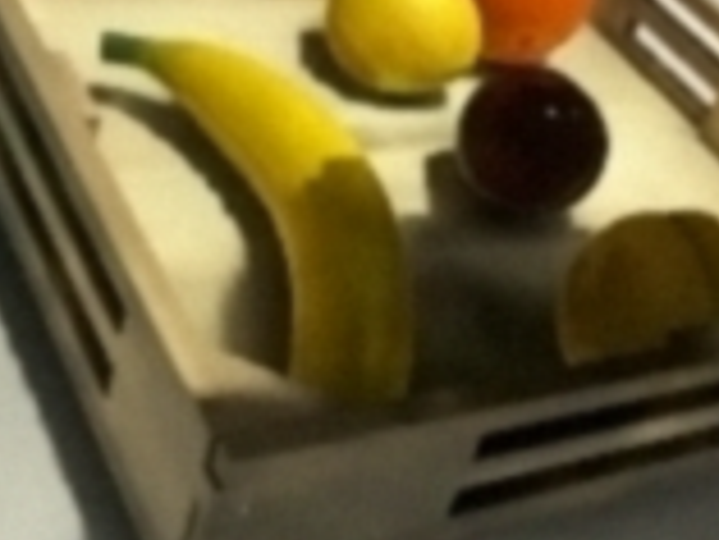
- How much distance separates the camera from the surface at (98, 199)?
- Roughly 348 millimeters from the viewpoint.
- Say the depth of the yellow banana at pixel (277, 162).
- 417 millimeters from the camera.
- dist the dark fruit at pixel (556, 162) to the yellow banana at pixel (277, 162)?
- Best guess: 94 millimeters.
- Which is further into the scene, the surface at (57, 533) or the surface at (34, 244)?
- The surface at (34, 244) sits farther back.
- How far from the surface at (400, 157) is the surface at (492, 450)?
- Roughly 170 millimeters in a straight line.
